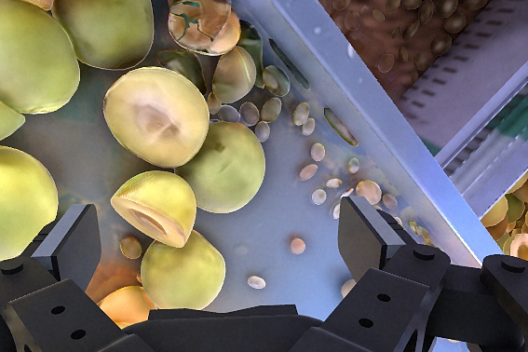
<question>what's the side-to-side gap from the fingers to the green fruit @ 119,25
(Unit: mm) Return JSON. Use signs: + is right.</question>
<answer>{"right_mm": -48}</answer>
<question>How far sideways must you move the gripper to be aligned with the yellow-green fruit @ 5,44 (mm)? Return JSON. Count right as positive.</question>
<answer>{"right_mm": -98}</answer>
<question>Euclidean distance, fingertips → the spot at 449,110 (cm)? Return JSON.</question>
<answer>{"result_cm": 42.1}</answer>
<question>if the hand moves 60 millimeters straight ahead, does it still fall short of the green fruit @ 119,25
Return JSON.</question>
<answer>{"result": true}</answer>
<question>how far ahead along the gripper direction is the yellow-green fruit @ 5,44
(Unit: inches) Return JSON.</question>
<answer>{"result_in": 2.6}</answer>
